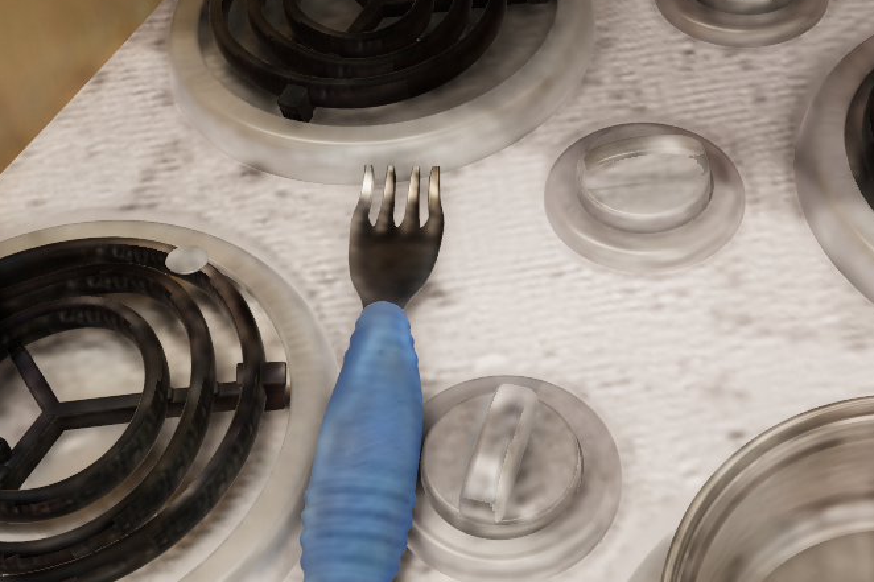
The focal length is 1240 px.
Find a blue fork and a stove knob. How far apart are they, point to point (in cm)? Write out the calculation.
Blue fork: at (386, 407), depth ≈ 27.7 cm
Stove knob: at (639, 162), depth ≈ 32.3 cm
Gap across the image ≈ 8.6 cm
Depth gap = 32.3 − 27.7 = 4.6 cm
Distance = √(gap across the image² + depth gap²) = √(8.6² + 4.6²) = 9.8 cm
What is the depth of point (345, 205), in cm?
34.6
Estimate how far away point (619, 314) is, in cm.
31.3
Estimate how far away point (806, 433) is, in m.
0.23
